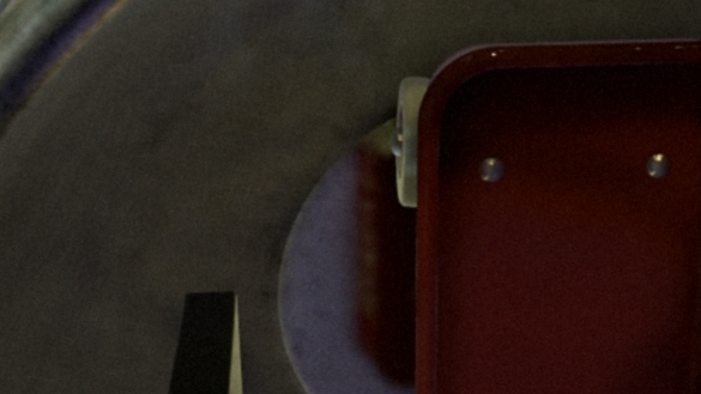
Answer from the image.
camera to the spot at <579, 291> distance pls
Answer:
175 millimetres
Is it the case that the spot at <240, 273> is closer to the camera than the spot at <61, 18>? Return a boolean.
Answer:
false
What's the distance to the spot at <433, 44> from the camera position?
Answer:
186 millimetres
